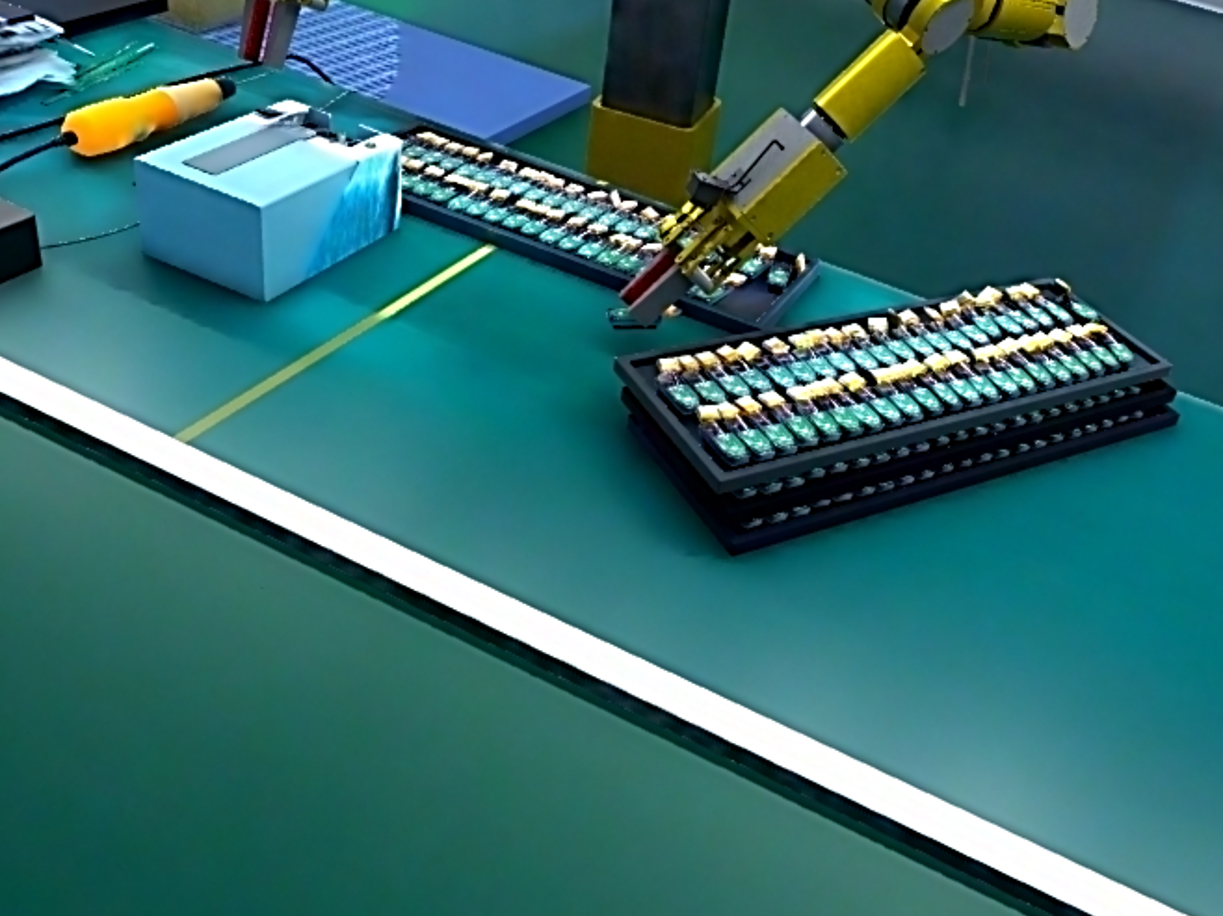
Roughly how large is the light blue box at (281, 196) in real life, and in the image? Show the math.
Real size ≈ 23.3 cm
Edges: (143, 252), (401, 149)
Size in the image = √((401 - 143)² + (252 - 149)²) = 278 px
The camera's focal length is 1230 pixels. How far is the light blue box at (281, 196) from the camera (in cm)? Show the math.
Distance = focal length · real size / size in the image = 1230 · 23.3 / 278 = 103.1 cm
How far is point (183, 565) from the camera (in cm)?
77.0
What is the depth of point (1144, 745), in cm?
78.9
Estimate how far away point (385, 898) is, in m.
0.611
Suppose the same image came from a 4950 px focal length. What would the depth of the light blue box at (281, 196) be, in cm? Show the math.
Distance = focal length · real size / size in the image = 4950 · 23.3 / 278 = 414.9 cm
